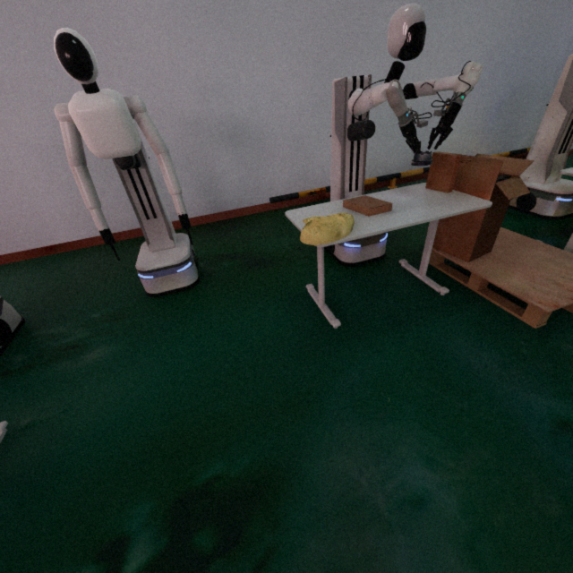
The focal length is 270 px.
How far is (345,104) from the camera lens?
2.057m

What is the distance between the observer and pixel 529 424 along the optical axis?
127.4 cm

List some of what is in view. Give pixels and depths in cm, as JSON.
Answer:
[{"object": "brown cardboard box", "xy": [372, 204], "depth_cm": 171.2}]

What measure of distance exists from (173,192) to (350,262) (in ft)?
5.130

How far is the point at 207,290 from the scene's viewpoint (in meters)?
2.435

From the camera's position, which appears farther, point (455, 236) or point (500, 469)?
point (455, 236)

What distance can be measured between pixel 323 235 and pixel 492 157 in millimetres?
1677

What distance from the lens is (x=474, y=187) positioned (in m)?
1.901

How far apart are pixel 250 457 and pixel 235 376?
0.479 m

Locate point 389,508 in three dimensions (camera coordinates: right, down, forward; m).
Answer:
(0.405, 0.871, 1.070)

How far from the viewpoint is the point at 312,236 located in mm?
1439

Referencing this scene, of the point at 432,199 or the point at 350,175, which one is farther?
the point at 350,175

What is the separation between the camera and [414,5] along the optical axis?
1.459m

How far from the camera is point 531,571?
2.964ft

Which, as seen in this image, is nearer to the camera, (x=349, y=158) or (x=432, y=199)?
(x=432, y=199)

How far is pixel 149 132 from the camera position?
5.944ft

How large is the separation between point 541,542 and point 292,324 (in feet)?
4.804

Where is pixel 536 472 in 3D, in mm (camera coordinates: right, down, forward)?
(1029, 764, 1123)
